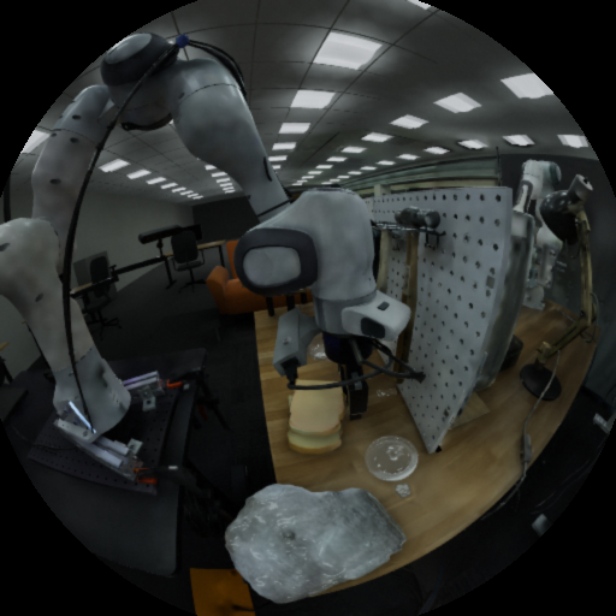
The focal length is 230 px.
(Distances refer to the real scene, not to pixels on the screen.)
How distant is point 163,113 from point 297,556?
27.22 inches

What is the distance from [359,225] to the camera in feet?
0.76

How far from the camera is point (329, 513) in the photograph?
210 millimetres

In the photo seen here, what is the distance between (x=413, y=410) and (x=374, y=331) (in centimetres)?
25.4

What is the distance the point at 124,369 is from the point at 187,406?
329 millimetres

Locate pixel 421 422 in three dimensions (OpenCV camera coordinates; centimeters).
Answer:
(20.9, 21.1, 34.0)

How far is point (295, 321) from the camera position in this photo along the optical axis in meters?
0.32

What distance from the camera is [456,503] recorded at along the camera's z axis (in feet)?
0.65

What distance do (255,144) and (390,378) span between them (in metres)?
0.54

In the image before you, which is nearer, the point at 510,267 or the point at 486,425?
the point at 510,267

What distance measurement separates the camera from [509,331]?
32.9cm

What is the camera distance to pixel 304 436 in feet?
1.15

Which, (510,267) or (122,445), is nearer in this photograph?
(122,445)

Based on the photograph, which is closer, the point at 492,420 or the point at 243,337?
the point at 492,420

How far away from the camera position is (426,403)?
33.0cm

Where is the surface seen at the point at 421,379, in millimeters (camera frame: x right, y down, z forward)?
(98, 61, 170)

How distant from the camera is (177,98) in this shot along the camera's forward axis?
169mm
